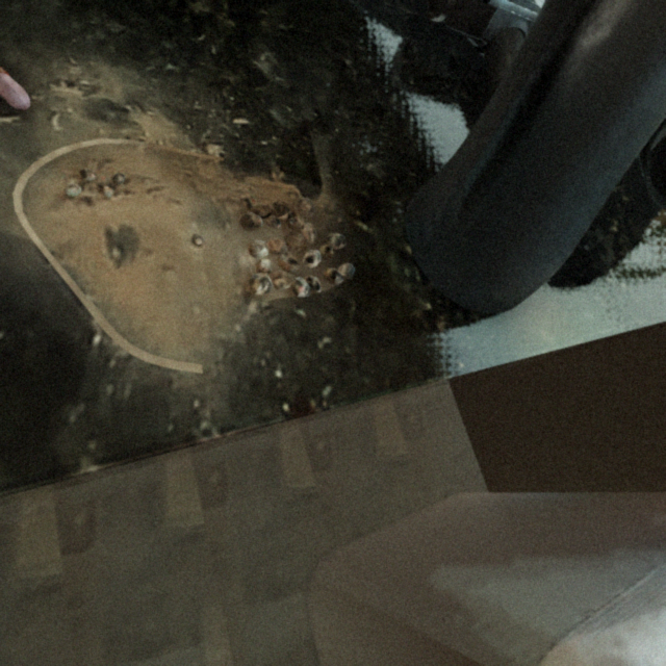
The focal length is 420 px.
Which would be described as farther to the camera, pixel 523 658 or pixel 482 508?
pixel 482 508

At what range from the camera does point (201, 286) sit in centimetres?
19.0

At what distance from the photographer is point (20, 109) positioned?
187mm

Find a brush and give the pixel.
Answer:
[13, 91]

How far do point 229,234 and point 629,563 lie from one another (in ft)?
2.200

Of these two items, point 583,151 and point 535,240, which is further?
point 535,240

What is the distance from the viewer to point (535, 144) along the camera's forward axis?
165 mm

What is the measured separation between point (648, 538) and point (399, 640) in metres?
0.401

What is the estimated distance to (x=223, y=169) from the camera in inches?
8.60

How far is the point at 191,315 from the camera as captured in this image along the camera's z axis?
0.186 m

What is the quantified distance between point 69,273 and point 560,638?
22.86 inches

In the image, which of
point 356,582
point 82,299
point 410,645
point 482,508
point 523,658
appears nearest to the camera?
point 82,299

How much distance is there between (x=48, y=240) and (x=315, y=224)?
0.122 meters

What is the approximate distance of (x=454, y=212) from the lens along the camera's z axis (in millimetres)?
203

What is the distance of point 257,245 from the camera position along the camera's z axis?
0.202 meters

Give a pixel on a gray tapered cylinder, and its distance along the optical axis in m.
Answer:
[512, 184], 0.177 m

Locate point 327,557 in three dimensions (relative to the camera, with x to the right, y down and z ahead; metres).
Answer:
(-0.015, 0.575, 1.087)

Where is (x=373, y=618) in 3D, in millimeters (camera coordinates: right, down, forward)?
(71, 507, 752)

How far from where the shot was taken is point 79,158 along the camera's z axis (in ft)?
0.633
